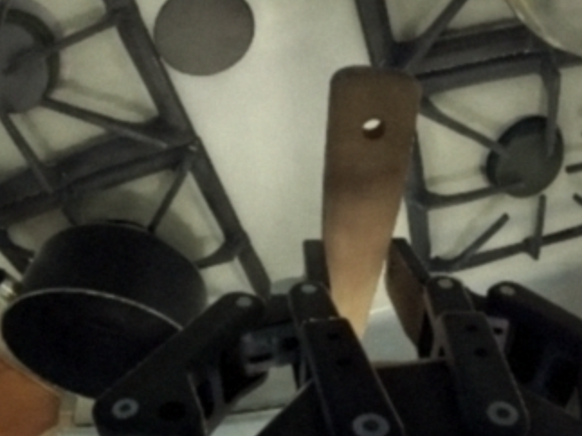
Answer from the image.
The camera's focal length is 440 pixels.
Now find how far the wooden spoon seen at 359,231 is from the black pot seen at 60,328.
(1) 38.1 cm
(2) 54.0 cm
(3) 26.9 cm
1
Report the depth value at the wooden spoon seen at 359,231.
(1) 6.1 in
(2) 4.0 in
1
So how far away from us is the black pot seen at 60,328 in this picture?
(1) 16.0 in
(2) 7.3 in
1
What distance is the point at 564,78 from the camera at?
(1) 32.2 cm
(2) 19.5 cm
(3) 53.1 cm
1
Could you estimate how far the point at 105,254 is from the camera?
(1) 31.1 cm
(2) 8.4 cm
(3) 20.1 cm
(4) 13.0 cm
1
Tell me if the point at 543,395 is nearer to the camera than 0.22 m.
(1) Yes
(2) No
1
